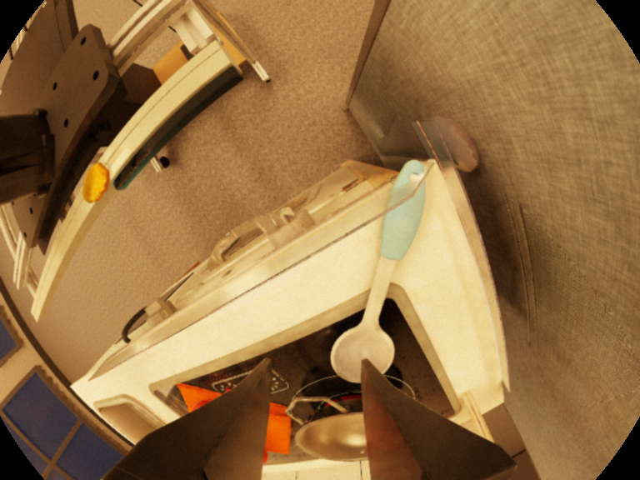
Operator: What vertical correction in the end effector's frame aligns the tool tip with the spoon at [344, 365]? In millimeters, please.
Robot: 16 mm down.
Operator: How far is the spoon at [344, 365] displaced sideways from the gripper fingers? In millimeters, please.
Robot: 17 mm right.
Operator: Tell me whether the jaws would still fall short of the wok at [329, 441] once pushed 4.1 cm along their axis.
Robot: Yes.
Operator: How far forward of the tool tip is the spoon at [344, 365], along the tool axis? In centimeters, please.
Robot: 4.0 cm.
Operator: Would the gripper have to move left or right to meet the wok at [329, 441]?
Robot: Right.
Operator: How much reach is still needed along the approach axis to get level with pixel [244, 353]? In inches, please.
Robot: 2.3 in.
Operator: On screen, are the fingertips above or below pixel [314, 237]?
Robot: Below.
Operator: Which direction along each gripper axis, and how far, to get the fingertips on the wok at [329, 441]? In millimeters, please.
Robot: 10 mm right, then 121 mm down, then 82 mm forward.
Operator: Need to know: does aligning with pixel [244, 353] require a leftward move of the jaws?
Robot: Yes.
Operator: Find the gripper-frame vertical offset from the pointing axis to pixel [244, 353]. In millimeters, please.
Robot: 18 mm down.
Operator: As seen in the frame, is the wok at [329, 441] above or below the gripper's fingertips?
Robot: Below.
